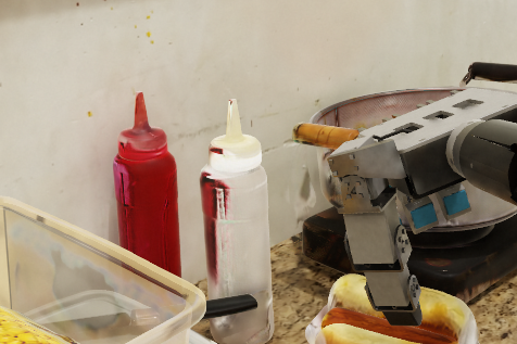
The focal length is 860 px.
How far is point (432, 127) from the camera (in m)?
0.610
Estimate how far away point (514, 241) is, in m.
0.952
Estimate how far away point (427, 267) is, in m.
0.893
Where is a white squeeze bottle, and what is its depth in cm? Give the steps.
Position in the image: (246, 270)
Edges: (205, 257), (270, 252)
Size in pixels = √((270 - 205)² + (257 - 252)²) = 65 px
Real size ≈ 6.2 cm
Distance from the camera = focal length · real size / size in pixels = 860 · 6.2 / 65 = 82.0 cm
